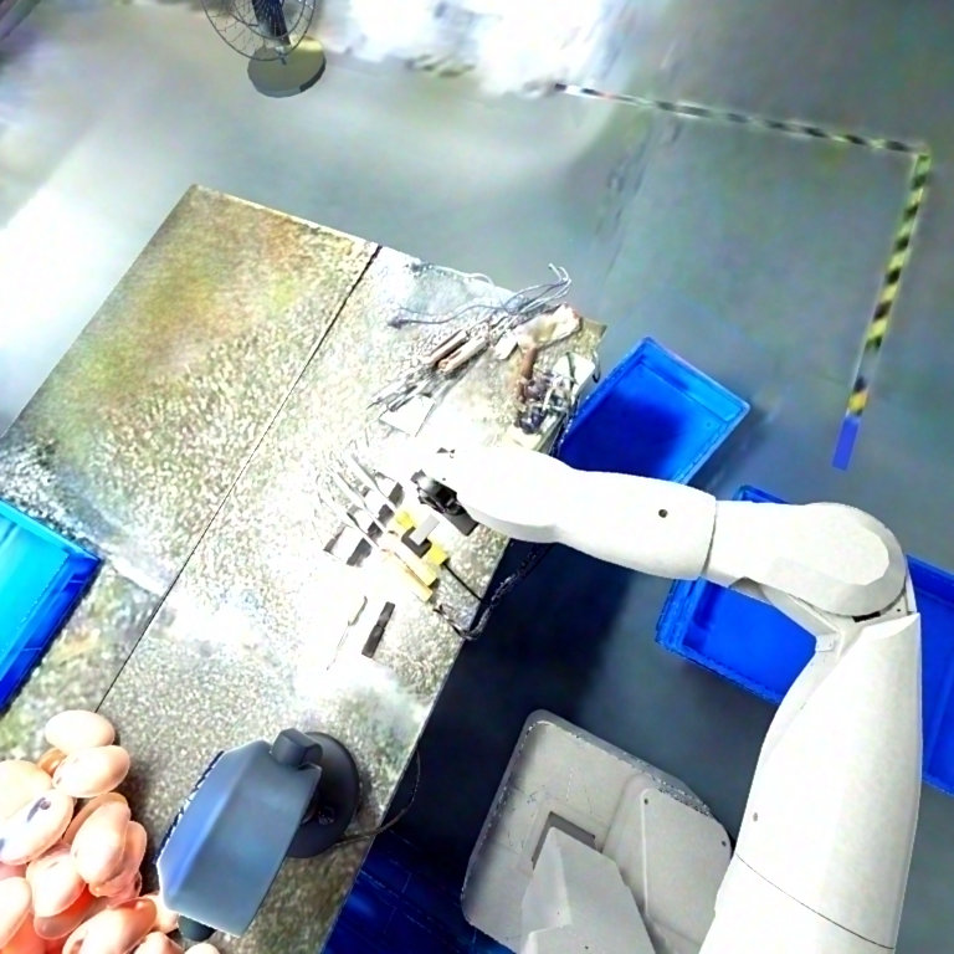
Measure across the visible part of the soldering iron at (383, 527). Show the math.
Real size ≈ 32.4 cm
Opposite edges: (318, 459), (433, 581)
Apparent size = √((433 − 318)² + (581 − 459)²) = 168 px
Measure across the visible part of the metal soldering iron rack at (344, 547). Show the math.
Real size ≈ 7.0 cm
Opposite edges: (330, 535), (361, 554)
Apparent size = √((361 − 330)² + (554 − 535)²) = 36 px
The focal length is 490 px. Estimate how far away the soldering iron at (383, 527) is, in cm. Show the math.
Depth = focal length × real size ÷ apparent size = 490 × 32.4 ÷ 168 = 94.5 cm
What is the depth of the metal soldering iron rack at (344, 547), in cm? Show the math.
Depth = focal length × real size ÷ apparent size = 490 × 7.0 ÷ 36 = 95.3 cm
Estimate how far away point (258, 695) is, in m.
0.907
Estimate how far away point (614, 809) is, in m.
1.238
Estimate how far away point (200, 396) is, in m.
1.103
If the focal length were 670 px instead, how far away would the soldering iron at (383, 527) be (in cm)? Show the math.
Depth = focal length × real size ÷ apparent size = 670 × 32.4 ÷ 168 = 129.2 cm
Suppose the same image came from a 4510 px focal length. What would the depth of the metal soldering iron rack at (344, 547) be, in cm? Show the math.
Depth = focal length × real size ÷ apparent size = 4510 × 7.0 ÷ 36 = 876.9 cm
